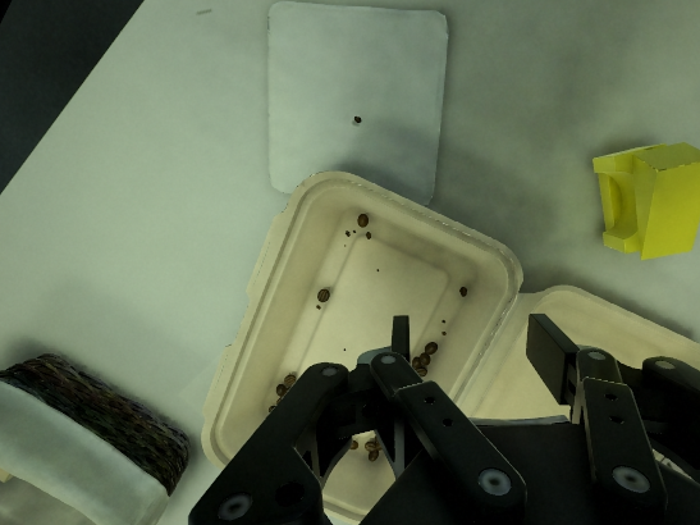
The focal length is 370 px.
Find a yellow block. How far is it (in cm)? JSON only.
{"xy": [682, 196], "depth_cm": 19.9}
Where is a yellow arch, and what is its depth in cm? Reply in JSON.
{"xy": [626, 229], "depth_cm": 23.3}
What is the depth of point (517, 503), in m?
0.065
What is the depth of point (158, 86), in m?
0.264
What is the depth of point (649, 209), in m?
0.205
